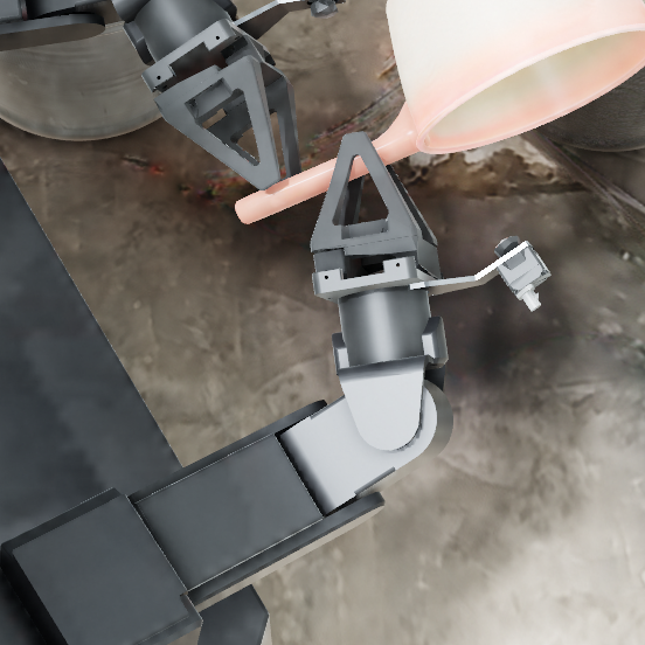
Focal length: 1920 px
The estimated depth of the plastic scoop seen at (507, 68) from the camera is 3.7 feet.
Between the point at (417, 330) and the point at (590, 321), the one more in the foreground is the point at (417, 330).
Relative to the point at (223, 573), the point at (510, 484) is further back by 1.3 feet.
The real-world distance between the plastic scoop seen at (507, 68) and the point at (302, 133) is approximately 1.9 feet.
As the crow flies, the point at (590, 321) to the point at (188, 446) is 1.2 feet.
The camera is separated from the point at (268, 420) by 5.2 feet.
